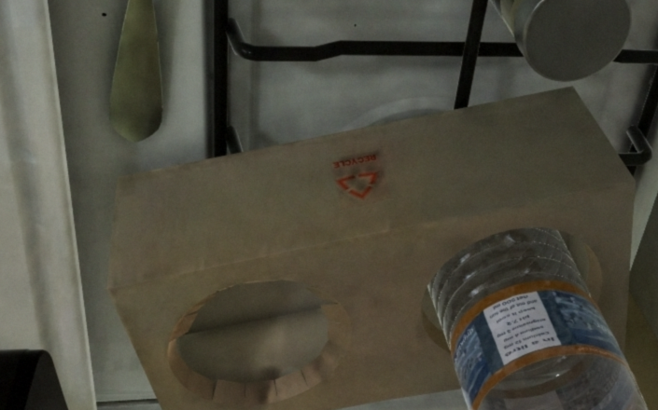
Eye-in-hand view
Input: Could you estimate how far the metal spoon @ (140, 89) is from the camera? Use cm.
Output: 41.1 cm
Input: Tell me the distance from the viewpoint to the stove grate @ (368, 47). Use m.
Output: 0.397 m
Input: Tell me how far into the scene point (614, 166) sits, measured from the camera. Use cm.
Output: 36.4 cm
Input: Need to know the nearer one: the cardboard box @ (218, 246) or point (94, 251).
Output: the cardboard box @ (218, 246)
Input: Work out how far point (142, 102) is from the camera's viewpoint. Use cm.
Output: 41.6 cm
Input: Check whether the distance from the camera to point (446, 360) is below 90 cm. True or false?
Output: true
